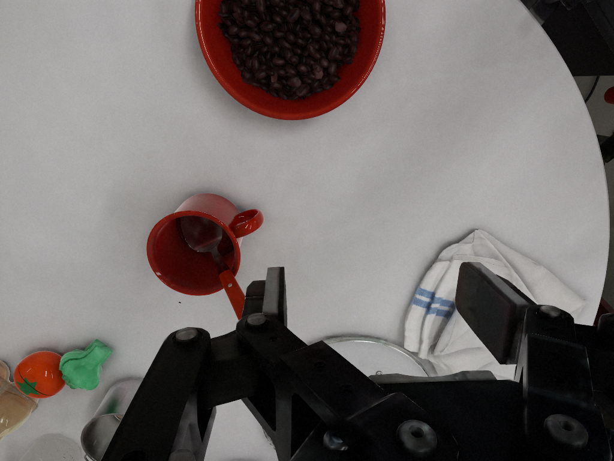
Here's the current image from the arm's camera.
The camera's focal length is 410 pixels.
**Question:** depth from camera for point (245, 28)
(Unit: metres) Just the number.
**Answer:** 0.384

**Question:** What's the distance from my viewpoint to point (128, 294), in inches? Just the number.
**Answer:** 20.2

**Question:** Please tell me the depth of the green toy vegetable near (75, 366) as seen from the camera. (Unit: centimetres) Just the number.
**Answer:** 50.6

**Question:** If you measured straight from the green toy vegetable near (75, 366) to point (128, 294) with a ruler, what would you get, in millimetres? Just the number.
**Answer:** 107

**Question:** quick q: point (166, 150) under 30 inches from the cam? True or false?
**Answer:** True

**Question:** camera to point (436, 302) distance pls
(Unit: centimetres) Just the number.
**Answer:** 51.1

